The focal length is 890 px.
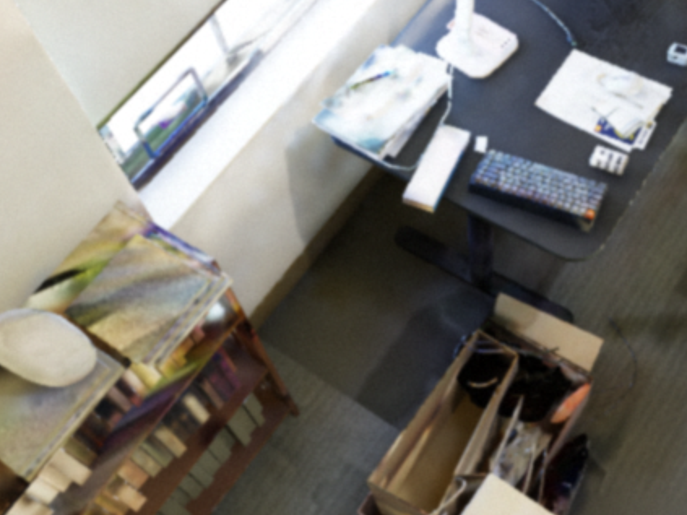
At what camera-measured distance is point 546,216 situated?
2138 millimetres

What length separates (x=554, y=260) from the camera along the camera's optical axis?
2.896m

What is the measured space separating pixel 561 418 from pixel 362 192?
1068 millimetres

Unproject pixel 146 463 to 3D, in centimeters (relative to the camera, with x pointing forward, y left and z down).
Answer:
(224.8, 49.3, 51.9)

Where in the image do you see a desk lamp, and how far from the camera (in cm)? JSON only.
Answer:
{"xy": [481, 62], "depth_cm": 239.7}

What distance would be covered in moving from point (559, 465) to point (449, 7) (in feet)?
4.352

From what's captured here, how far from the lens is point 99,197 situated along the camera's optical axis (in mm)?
2003

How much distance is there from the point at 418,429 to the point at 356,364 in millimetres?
425

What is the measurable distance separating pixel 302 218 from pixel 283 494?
85.1 centimetres

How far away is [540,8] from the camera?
2.476 meters

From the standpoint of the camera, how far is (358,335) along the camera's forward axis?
2.863 m

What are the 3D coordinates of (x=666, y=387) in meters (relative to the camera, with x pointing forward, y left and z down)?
(2.632, -0.974, 0.391)

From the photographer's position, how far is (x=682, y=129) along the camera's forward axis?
307.9cm

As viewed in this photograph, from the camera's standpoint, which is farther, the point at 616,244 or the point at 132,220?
the point at 616,244

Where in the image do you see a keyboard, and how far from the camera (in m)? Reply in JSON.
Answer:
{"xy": [540, 197], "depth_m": 2.122}

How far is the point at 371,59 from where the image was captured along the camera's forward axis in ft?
7.876

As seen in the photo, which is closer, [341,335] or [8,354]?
[8,354]

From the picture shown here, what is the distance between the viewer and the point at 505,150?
225.8 cm

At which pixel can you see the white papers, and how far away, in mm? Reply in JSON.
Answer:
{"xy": [557, 91], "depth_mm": 2324}

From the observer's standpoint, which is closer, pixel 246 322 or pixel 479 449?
pixel 246 322
